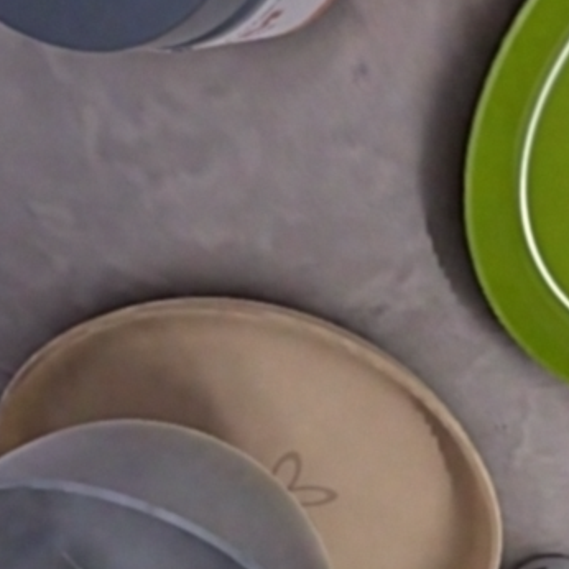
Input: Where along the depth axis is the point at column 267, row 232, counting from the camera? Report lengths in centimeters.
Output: 20.2
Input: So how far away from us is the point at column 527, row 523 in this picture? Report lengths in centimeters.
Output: 22.8
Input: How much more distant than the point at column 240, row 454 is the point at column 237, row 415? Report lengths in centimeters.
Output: 6.6
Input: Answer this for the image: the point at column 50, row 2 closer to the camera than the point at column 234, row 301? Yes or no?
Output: yes
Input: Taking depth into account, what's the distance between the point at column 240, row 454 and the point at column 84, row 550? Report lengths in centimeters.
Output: 9.1
